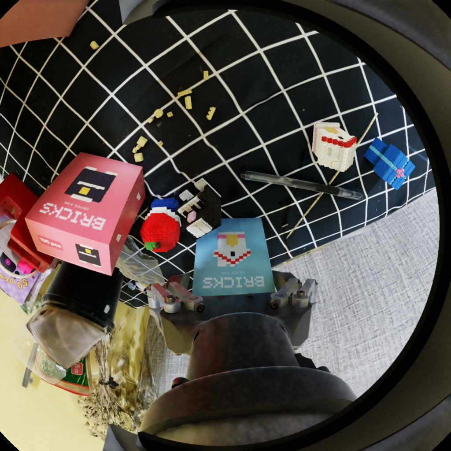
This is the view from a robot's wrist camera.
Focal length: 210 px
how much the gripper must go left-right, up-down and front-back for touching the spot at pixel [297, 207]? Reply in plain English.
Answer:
The arm brings its fingertips to the spot at pixel [297, 207] by translating the gripper 8.4 cm to the right, 7.3 cm up and 2.0 cm forward.
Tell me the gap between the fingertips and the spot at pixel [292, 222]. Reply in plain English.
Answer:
Distance from the fingertips to the spot at pixel [292, 222]: 10.6 cm.
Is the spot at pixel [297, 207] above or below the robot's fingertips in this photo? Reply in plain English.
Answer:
The spot at pixel [297, 207] appears above the robot's fingertips in the photo.
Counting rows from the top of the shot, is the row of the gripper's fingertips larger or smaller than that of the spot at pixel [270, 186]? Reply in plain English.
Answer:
The row number is larger for the gripper's fingertips.
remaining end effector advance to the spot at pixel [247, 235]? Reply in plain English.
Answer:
The gripper's remaining advance to be level with the spot at pixel [247, 235] is 0.8 cm.
